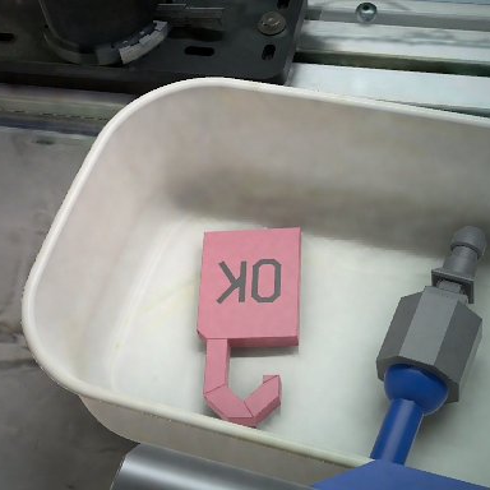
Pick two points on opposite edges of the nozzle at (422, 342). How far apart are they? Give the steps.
True size ≈ 3.5 cm
Edges: (388, 330), (473, 360)
Size in the image = √((473 − 388)² + (360 − 330)²) = 90 px
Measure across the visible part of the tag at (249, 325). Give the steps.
True size ≈ 4.5 cm
Edges: (196, 324), (299, 327)
Size in the image = √((299 − 196)² + (327 − 324)²) = 103 px
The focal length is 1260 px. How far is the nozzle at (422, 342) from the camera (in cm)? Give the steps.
Distance from the camera = focal length × true size ÷ size in the image = 1260 × 3.5 ÷ 90 = 49.0 cm
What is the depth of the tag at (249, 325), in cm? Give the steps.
Distance from the camera = focal length × true size ÷ size in the image = 1260 × 4.5 ÷ 103 = 55.0 cm
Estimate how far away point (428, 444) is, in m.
0.509
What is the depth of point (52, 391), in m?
0.559
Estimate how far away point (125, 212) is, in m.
0.573
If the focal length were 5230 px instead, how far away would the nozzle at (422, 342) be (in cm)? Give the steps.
Distance from the camera = focal length × true size ÷ size in the image = 5230 × 3.5 ÷ 90 = 203.4 cm
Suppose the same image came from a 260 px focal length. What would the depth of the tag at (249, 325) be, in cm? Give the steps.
Distance from the camera = focal length × true size ÷ size in the image = 260 × 4.5 ÷ 103 = 11.4 cm
